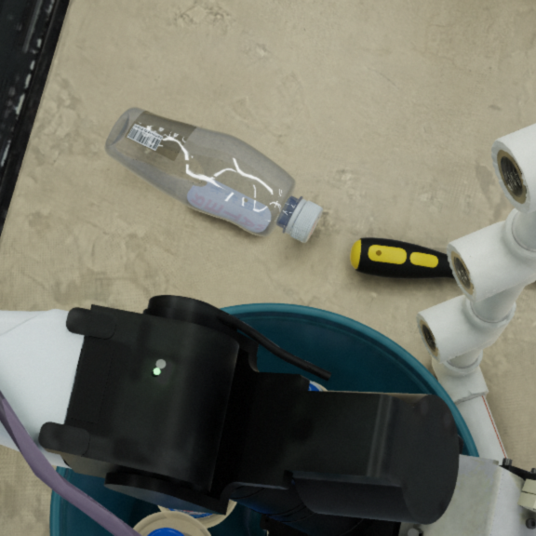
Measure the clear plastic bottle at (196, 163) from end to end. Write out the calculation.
Real size ≈ 16.3 cm
Opposite edges: (115, 123), (298, 214)
Apparent size = sqrt((298 - 115)^2 + (214 - 123)^2) = 204 px
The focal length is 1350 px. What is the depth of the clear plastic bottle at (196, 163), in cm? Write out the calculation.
Depth = focal length * real size / apparent size = 1350 * 16.3 / 204 = 107.9 cm
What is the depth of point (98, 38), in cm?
113.7
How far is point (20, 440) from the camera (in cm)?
55.3
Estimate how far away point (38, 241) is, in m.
1.09
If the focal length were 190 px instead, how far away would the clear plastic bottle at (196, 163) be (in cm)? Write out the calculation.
Depth = focal length * real size / apparent size = 190 * 16.3 / 204 = 15.2 cm
